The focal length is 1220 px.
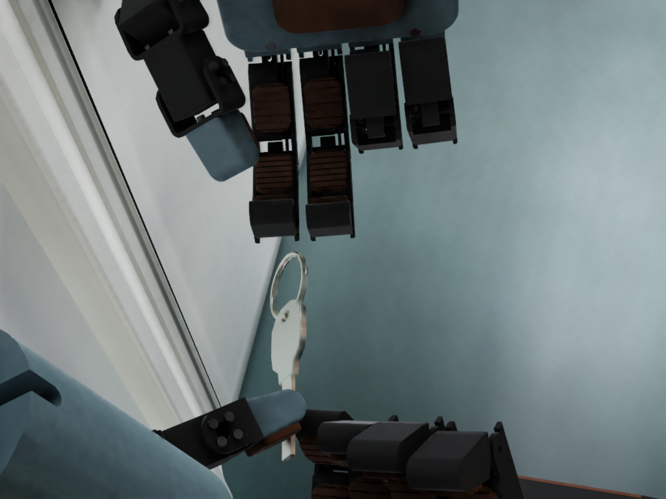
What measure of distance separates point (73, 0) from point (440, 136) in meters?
0.387

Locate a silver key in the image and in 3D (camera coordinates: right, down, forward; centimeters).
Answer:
[283, 331], at (-2.0, 3.4, 50.3)

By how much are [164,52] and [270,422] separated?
6.39 inches

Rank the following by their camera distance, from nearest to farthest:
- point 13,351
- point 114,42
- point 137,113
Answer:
point 13,351, point 114,42, point 137,113

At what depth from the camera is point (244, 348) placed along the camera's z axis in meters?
1.592

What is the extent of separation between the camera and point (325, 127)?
59.2cm

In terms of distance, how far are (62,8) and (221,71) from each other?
349mm

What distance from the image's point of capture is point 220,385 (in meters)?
1.487

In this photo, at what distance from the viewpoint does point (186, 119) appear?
1.732 feet

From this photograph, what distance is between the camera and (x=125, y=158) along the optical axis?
99.9cm

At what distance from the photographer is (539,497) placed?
4.074 ft

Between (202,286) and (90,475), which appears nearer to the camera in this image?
(90,475)

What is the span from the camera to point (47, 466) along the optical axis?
25.7 cm

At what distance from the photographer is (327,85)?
588 millimetres

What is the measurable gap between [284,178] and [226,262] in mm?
838

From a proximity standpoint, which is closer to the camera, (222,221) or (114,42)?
(114,42)

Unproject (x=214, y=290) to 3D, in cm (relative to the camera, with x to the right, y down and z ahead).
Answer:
(-13.3, 4.6, 137.7)

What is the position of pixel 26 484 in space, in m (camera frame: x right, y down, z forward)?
(-0.064, 0.049, 0.254)
